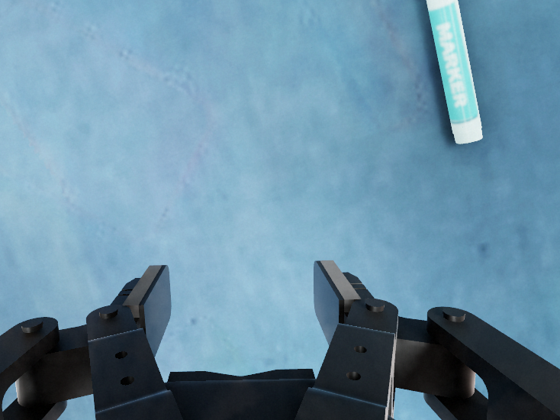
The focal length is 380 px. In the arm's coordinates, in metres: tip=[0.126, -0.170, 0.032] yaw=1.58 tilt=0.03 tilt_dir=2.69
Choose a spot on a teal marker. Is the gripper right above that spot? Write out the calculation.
Teal marker: at (448, 11)
Spot straight below the gripper: (239, 218)
Error right in the image ≈ 0.136 m
Error up in the image ≈ 0.131 m
Image right, in the arm's axes = (cos(yaw), sin(yaw)) = (cos(1.58), sin(1.58)) = (-0.009, 1.000)
Image up, in the arm's axes = (-sin(yaw), cos(yaw)) = (-1.000, -0.009)
Move = error right × image right + error up × image up = 0.136 × (-0.009, 1.000) + 0.131 × (-1.000, -0.009) = (-0.132, 0.135) m
Target = tip + move = (0.126, -0.170) + (-0.132, 0.135) = (-0.006, -0.035) m
Length of the move = √((-0.132)² + 0.135²) = 0.189 m
Lined up (within 0.02 m)? 0.189 ≥ 0.02, so no
